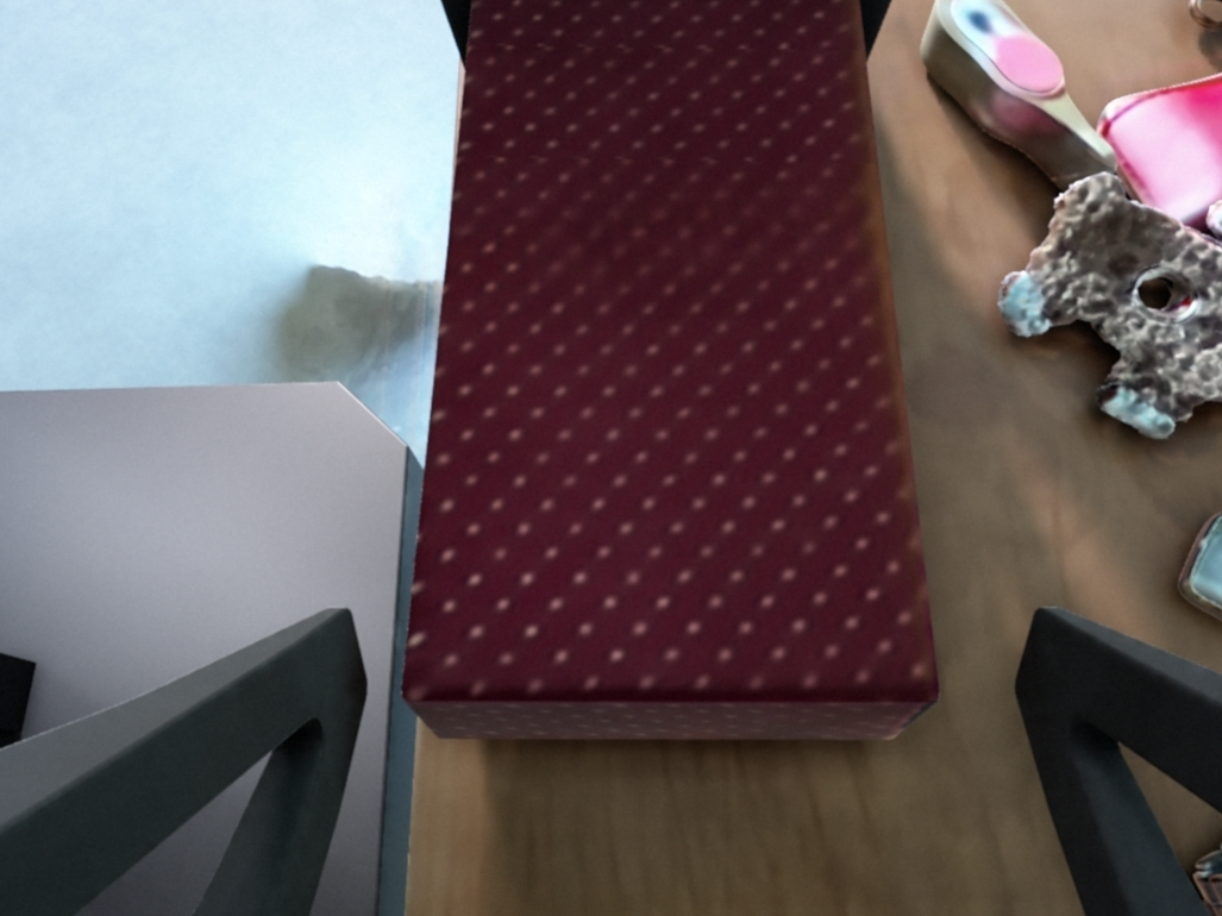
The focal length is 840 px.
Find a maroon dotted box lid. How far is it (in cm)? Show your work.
Pixel: (586, 358)
Endpoints: (436, 344), (899, 344)
Apparent size = 899 - 436 = 463 px
Physical size ≈ 6.6 cm
Depth = focal length * physical size / apparent size = 840 * 6.6 / 463 = 12.0 cm
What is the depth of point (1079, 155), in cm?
16.7
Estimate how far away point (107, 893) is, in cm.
56.7
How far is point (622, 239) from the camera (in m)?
0.125
